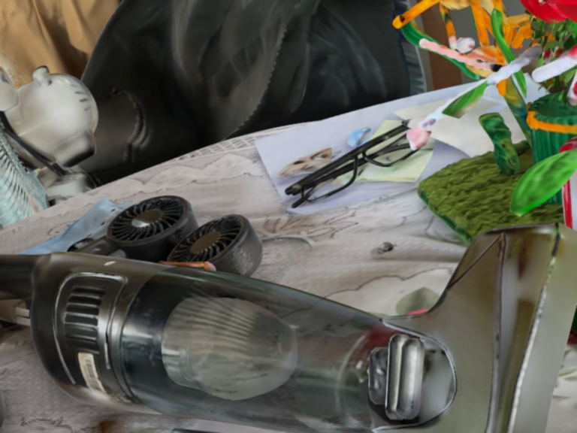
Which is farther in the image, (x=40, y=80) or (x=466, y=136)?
(x=40, y=80)

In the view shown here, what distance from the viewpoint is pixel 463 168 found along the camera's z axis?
1.258 meters

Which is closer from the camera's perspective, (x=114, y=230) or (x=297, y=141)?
(x=114, y=230)

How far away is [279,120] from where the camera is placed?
5.321ft

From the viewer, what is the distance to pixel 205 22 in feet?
6.259

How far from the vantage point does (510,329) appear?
81.1 centimetres

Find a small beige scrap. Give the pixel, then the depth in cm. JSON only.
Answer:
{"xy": [312, 161], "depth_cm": 136.3}

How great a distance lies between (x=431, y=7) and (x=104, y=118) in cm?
67.8

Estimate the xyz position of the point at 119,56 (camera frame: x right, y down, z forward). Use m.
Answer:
(-0.260, -0.245, 2.132)

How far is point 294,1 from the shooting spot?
1.658 meters

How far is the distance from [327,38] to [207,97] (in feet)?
1.412

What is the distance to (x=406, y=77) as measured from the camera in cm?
169.3

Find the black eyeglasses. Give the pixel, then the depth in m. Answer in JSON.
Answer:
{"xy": [382, 146], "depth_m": 1.338}

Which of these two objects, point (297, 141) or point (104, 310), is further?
point (297, 141)

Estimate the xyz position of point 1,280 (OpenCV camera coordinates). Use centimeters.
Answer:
(-23.6, 5.2, 114.1)

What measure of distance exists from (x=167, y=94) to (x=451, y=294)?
132.6cm

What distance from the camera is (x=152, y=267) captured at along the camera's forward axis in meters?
1.008

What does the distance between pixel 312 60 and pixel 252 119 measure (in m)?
0.106

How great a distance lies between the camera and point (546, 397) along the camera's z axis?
0.809m

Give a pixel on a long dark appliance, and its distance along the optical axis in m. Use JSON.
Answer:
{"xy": [74, 324], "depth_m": 0.994}
